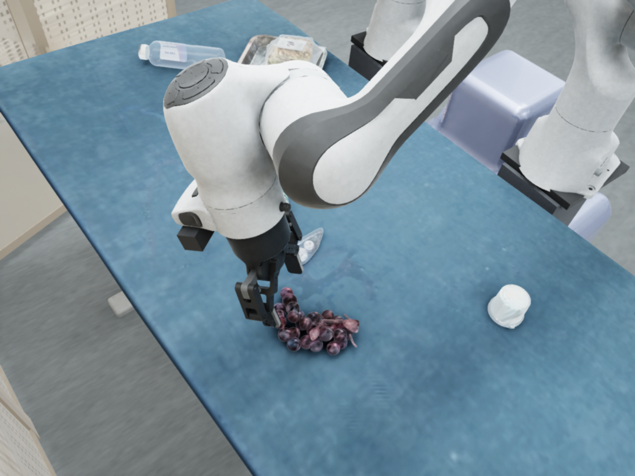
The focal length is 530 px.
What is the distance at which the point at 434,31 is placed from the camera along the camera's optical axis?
443 mm

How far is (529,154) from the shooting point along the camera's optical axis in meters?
1.038

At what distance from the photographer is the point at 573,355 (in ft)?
2.647

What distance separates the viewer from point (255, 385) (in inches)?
28.86

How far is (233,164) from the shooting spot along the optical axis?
51.7cm

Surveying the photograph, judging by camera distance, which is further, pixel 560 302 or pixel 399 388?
pixel 560 302

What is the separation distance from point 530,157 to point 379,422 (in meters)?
0.613

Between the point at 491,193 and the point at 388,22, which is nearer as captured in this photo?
the point at 491,193

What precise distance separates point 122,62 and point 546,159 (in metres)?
0.922

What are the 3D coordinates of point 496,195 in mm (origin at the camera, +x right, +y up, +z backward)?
(343, 81, -1016)

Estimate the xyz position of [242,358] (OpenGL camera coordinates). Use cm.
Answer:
(-10.7, -17.2, -75.7)

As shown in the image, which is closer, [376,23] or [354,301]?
[354,301]

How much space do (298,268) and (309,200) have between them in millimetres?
278

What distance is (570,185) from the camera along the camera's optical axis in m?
1.009

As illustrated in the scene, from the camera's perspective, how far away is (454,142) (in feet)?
4.374

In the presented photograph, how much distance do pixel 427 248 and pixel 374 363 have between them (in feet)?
0.803

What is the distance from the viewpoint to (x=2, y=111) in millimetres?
1051
